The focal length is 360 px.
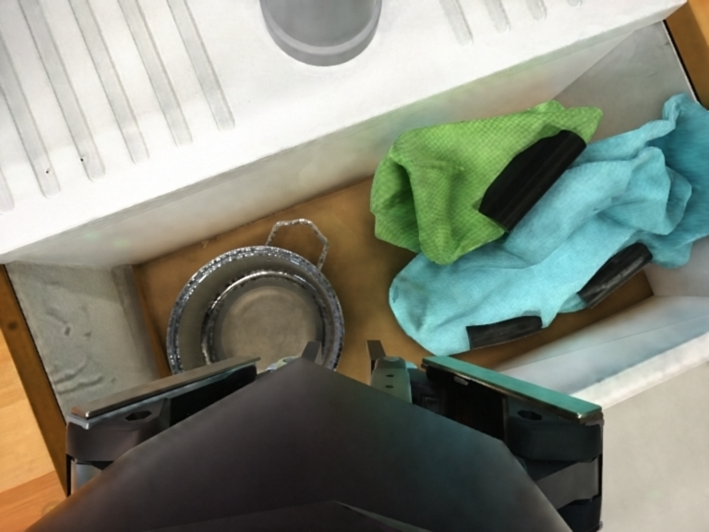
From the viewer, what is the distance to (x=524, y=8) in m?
0.160

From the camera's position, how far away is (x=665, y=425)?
2.453 ft

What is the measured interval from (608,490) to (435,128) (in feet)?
2.977

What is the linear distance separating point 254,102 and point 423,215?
8.5 cm

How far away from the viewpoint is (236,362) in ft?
0.422

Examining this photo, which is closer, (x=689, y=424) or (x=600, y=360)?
(x=600, y=360)

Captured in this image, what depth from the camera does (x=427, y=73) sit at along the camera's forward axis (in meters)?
0.156

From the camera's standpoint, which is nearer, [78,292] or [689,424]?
[78,292]

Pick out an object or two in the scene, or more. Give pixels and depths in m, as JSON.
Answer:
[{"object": "green cloth", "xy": [493, 188], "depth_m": 0.168}]

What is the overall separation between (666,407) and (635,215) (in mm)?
811

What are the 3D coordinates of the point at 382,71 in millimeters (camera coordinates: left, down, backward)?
(-12, -83, -154)

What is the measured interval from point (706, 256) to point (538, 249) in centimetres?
11.2

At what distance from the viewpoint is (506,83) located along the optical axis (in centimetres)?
19.0

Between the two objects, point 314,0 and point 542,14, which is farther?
point 542,14

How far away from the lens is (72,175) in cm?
14.3

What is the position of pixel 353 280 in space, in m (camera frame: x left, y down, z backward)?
(0.001, 0.009, -0.236)

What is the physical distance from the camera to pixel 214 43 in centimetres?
15.0

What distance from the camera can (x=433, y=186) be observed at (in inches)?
6.21
